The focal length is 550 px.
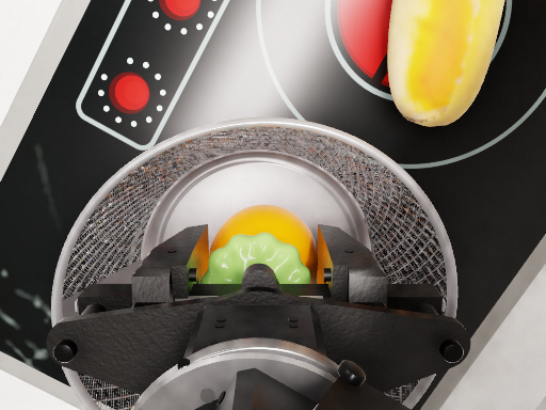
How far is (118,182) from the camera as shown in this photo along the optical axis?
0.16m

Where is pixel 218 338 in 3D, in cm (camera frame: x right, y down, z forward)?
(-1.1, 2.7, 11.2)

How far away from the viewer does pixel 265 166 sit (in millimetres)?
211

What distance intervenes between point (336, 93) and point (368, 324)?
0.341ft

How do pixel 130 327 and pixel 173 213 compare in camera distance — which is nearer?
pixel 130 327

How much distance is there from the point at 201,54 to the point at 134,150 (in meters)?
0.04

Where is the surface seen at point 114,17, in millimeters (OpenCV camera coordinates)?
(-58, -69, 201)

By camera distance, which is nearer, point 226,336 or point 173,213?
point 226,336

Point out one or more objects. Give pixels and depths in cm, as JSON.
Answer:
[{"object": "grey mesh container", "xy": [198, 196], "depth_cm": 21.4}]

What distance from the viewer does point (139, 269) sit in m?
0.14

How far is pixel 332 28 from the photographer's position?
20.3 cm

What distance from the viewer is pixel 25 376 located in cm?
23.3

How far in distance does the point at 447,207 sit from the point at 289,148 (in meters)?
0.07

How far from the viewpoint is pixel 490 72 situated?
20.7 cm

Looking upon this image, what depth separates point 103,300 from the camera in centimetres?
15.0

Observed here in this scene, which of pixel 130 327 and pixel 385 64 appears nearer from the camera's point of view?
pixel 130 327

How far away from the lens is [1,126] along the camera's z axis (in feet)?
0.69
